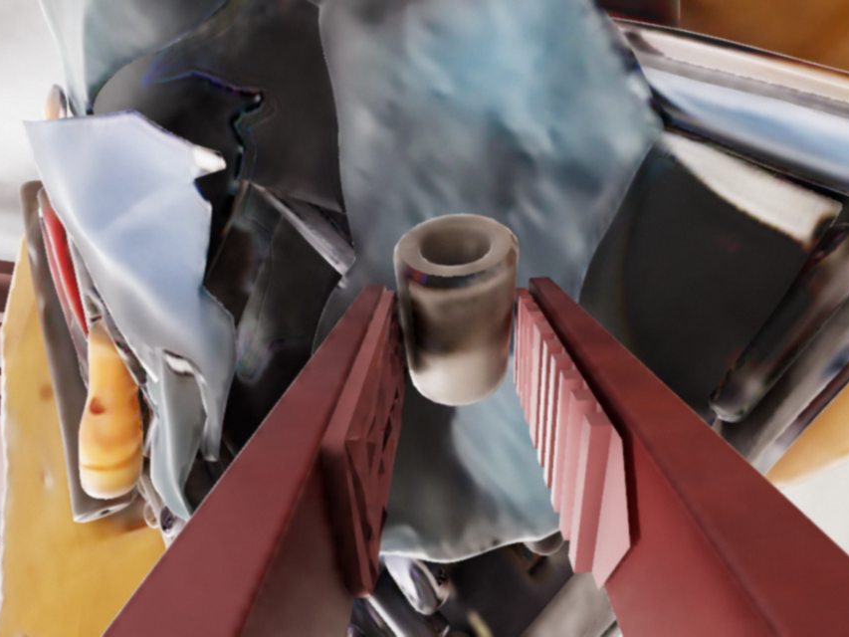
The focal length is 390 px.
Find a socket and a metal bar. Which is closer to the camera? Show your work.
Socket: at (471, 362), depth ≈ 7.4 cm
Metal bar: at (725, 117), depth ≈ 12.0 cm
Comparison: 7.4 < 12.0
Closer: socket
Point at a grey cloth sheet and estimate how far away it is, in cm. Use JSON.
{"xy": [89, 185], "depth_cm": 15.5}
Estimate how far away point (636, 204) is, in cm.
13.5
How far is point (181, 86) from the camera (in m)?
0.220
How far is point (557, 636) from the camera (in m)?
0.147
